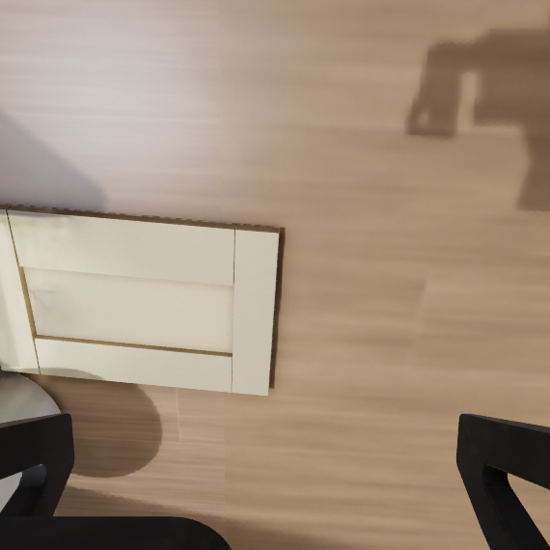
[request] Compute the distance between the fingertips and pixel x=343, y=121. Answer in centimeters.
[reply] 34.9 centimetres.
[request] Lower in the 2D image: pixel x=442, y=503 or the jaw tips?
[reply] Pixel x=442, y=503.
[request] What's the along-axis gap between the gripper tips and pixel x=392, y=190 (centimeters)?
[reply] 33.5 centimetres.
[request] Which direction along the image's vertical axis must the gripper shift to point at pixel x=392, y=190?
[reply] Up.
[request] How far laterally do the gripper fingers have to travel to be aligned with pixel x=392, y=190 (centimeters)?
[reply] Right 11.3 centimetres.
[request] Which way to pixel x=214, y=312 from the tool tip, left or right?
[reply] Left.
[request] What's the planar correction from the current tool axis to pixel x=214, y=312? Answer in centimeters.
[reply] Left 5.9 centimetres; down 6.4 centimetres.
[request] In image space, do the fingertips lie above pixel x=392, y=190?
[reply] No.
